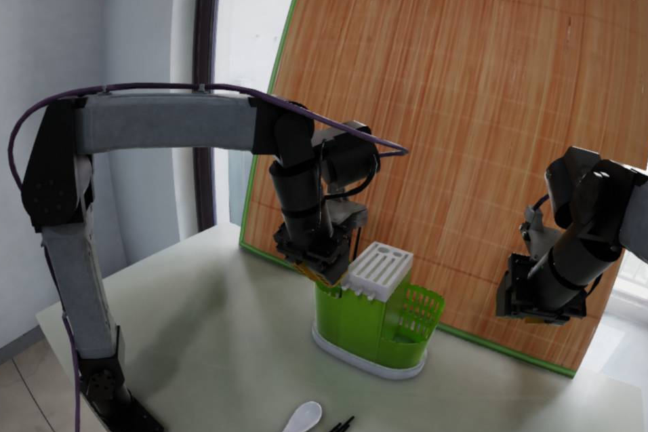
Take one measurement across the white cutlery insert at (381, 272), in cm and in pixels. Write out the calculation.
Actual span: about 8.2 cm
Endpoints: (353, 261), (401, 281)
Apparent span = sqrt((401 - 353)^2 + (281 - 261)^2) = 52 px
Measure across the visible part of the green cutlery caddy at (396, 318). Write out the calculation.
Actual span: about 22.6 cm
Endpoints: (317, 331), (442, 312)
Apparent span = sqrt((442 - 317)^2 + (331 - 312)^2) = 126 px
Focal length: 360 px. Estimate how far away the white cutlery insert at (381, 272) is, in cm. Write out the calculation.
Depth = focal length * actual span / apparent span = 360 * 8.2 / 52 = 56.8 cm
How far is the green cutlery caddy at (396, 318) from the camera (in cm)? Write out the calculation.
Depth = focal length * actual span / apparent span = 360 * 22.6 / 126 = 64.6 cm
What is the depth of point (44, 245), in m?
0.309
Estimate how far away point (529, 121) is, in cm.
58.2
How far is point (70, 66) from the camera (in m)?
1.087
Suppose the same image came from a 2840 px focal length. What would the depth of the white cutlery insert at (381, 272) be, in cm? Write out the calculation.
Depth = focal length * actual span / apparent span = 2840 * 8.2 / 52 = 447.8 cm
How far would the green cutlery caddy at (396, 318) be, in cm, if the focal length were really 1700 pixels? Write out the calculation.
Depth = focal length * actual span / apparent span = 1700 * 22.6 / 126 = 304.9 cm
